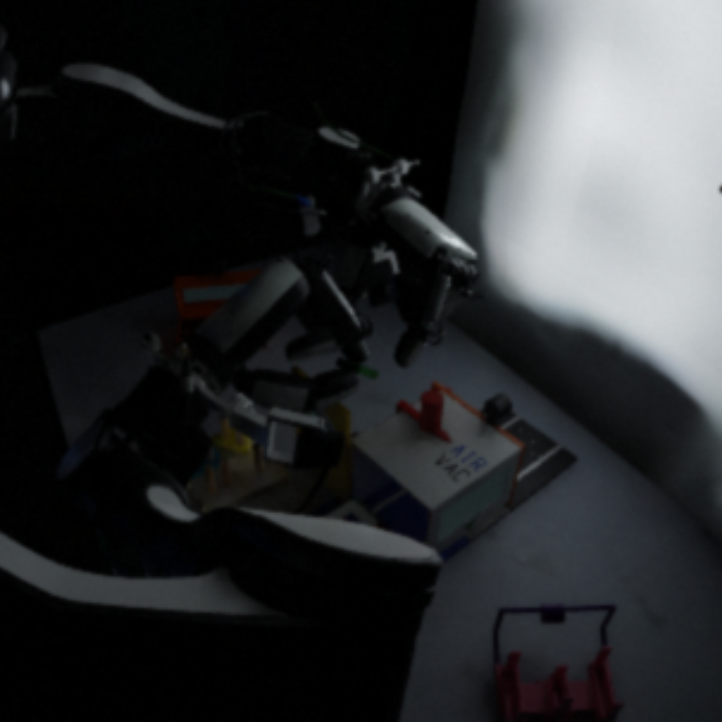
Now find how far the carrier seen at (549, 699) is from the spot at pixel (284, 442). Answer in a sentence. -> The vector from the spot at pixel (284, 442) to the carrier seen at (549, 699) has a length of 434 mm.
250 mm — is the carrier seen at (549, 699) closer than that to the camera? Return a boolean. -> false
Between the spot at pixel (685, 601) and the spot at pixel (284, 442), how much farther out is the latter? Answer in a sentence. -> The extra depth of the spot at pixel (284, 442) over the spot at pixel (685, 601) is 202 mm.
From this vantage point, how far off is the spot at pixel (391, 406)? Answer in a sentence. -> The spot at pixel (391, 406) sits 840 mm from the camera.
